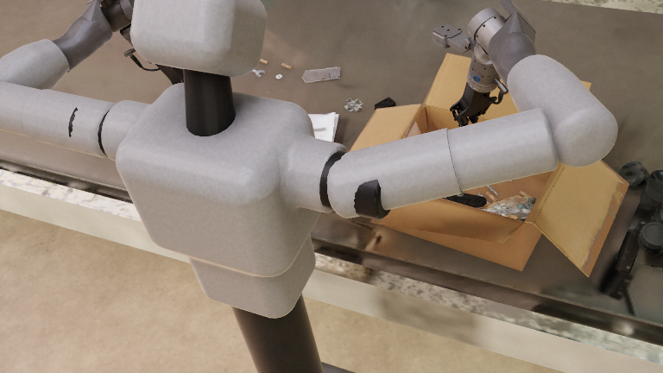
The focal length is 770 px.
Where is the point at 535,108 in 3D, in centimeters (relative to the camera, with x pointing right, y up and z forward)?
(26.9, 10.3, 101.5)

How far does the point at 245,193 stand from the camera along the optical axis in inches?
40.25

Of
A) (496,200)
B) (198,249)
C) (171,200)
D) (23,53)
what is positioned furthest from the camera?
(496,200)

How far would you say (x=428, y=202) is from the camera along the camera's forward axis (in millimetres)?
1402

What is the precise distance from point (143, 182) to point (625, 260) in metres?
0.869

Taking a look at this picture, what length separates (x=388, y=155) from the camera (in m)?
1.014

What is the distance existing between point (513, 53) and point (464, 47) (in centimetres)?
21.8

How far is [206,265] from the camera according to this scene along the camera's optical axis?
1245 mm

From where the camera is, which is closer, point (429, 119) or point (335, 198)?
point (335, 198)

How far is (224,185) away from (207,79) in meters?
0.147

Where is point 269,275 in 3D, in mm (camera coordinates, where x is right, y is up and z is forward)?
(-92, -133, 1149)

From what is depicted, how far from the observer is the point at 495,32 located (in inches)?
48.66

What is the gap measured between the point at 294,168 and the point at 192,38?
222 millimetres

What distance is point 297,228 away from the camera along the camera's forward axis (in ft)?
3.739

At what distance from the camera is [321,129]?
1.762 meters

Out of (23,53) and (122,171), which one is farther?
(23,53)

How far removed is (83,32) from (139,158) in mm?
500

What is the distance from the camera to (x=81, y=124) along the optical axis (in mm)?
1199

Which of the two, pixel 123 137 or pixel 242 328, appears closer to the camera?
pixel 123 137

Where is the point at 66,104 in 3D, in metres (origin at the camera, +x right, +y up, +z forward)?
(-0.422, 0.130, 1.229)

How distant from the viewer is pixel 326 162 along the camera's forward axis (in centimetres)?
104.2

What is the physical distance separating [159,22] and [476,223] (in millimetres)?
667

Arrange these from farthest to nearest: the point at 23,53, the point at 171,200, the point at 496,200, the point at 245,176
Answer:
the point at 496,200 > the point at 23,53 > the point at 171,200 > the point at 245,176
